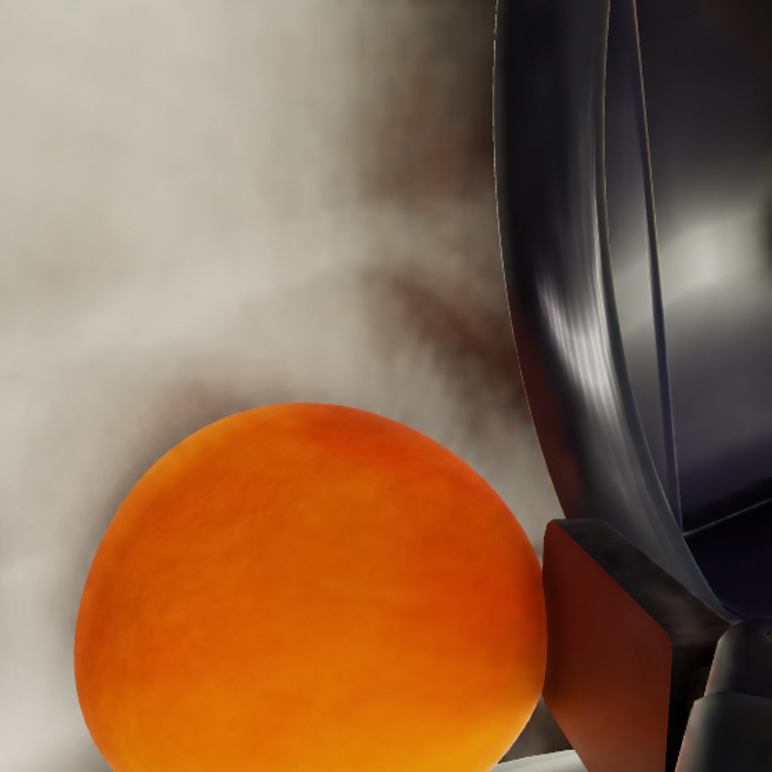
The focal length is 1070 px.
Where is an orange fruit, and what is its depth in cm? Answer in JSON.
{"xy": [310, 577], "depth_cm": 11.0}
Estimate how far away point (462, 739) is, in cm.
11.4
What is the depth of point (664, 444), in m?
0.145
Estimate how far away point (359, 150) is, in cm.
14.8
